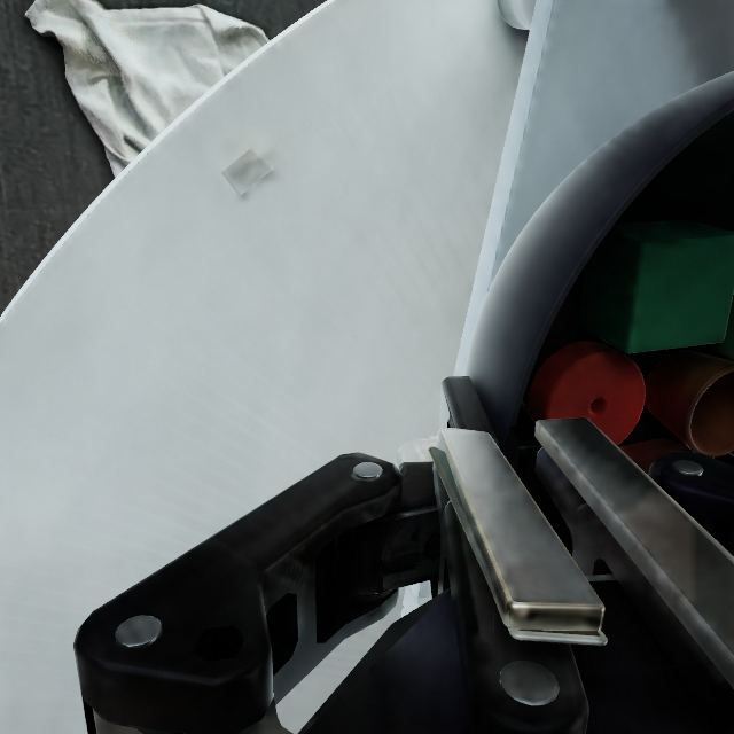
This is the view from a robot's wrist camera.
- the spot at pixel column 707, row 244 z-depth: 18.9 centimetres
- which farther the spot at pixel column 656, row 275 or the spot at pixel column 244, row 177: the spot at pixel column 244, row 177
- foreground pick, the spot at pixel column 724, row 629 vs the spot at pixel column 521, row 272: the spot at pixel column 724, row 629
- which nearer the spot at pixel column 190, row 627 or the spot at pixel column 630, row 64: the spot at pixel column 190, row 627
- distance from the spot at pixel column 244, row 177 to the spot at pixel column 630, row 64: 13.0 centimetres
